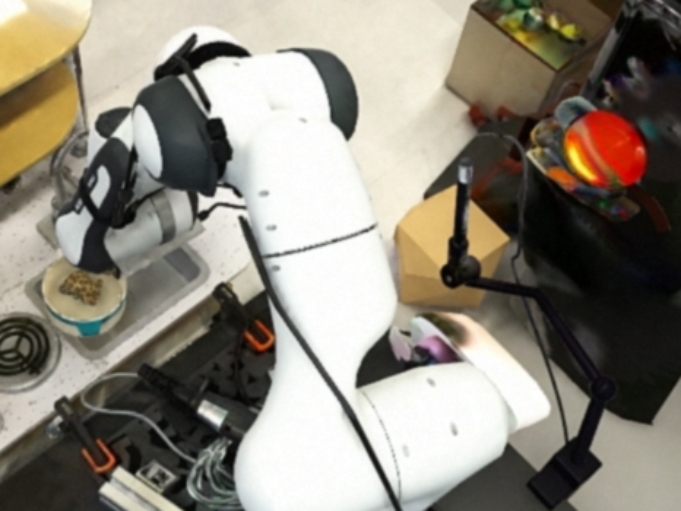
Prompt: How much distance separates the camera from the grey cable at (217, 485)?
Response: 1.28 m

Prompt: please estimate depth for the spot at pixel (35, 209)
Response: 1.72 m

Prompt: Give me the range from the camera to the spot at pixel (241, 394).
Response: 1.36 m

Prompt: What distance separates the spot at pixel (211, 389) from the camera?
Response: 1.37 m

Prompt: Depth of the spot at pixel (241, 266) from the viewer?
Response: 1.71 m

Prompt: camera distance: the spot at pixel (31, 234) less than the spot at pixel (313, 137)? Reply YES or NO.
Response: NO

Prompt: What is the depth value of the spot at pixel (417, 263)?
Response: 2.25 m

